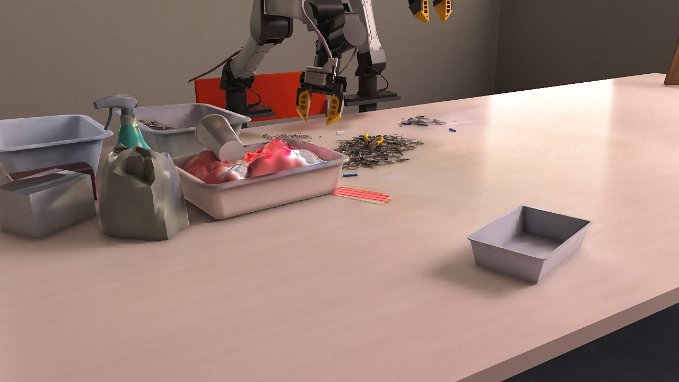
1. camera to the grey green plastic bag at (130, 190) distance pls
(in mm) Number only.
956
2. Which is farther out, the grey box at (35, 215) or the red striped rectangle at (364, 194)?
red striped rectangle
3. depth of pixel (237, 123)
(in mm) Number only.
1346
